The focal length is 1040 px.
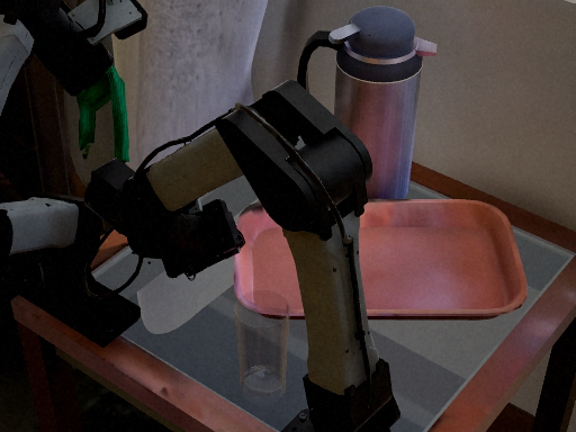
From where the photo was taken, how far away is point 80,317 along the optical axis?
132.1 centimetres

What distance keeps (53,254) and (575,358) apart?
79.2cm

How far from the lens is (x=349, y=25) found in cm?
139.1

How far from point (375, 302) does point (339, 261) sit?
16.53 inches

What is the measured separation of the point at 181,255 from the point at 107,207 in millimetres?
104

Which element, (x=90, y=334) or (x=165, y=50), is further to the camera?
(x=165, y=50)

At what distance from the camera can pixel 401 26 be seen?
4.528 feet

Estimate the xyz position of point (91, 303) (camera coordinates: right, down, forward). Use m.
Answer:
(-0.254, 0.113, 1.342)

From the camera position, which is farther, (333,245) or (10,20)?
(10,20)

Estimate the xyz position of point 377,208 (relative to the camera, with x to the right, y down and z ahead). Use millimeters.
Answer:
(128, -10, 1488)

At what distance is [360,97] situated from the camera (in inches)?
55.76

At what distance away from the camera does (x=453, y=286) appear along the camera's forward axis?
4.605 feet

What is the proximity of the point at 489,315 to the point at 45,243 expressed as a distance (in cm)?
55.7

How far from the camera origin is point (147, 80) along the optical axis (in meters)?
1.456

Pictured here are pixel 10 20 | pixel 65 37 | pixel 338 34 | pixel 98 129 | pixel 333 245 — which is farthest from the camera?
pixel 98 129

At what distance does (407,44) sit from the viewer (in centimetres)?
138.9

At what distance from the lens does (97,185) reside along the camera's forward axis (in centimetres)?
120.5
